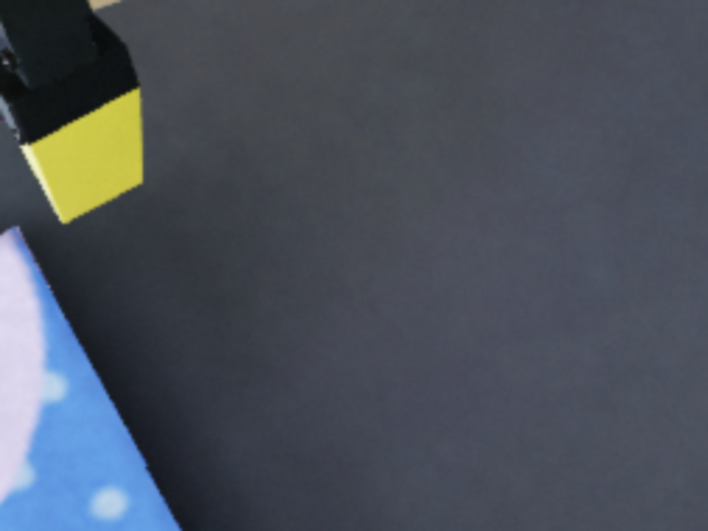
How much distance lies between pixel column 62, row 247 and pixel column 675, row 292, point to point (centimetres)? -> 16.8
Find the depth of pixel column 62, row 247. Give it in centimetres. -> 73.8
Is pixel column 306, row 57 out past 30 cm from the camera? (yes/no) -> Yes.
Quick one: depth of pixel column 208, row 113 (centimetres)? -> 76.2
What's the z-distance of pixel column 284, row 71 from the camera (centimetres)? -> 77.1
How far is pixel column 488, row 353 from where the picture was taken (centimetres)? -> 73.9
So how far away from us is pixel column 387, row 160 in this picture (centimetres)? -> 76.2
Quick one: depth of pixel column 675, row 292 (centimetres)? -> 75.4
